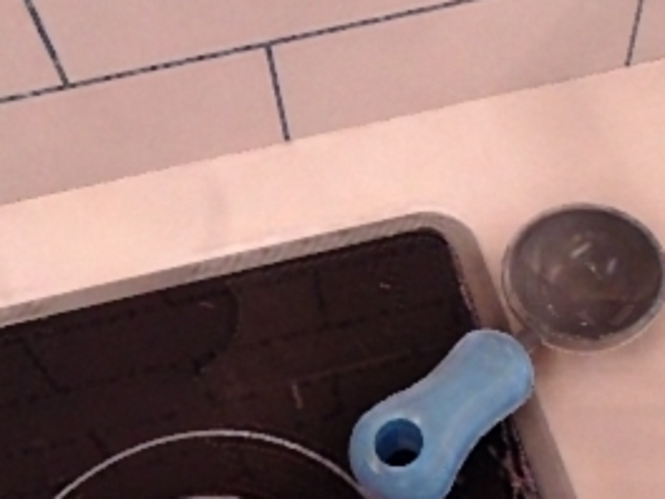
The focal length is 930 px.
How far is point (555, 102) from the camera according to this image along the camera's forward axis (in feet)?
0.857

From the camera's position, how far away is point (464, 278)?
22.5 centimetres

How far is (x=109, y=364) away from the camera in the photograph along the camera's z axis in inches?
8.72

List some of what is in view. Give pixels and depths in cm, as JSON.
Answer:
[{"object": "utensil", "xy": [595, 306], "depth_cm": 21.9}]

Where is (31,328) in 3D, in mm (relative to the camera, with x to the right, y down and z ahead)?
(-73, 19, 229)

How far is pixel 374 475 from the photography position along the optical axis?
181 mm

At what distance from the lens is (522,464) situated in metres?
0.196

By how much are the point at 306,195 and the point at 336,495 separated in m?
0.086

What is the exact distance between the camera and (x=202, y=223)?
249 millimetres

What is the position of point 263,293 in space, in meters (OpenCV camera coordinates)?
(-0.017, 0.011, 0.229)

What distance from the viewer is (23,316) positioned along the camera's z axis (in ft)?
0.760

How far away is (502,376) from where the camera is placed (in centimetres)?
18.7

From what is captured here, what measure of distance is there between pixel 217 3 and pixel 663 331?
13.0 cm
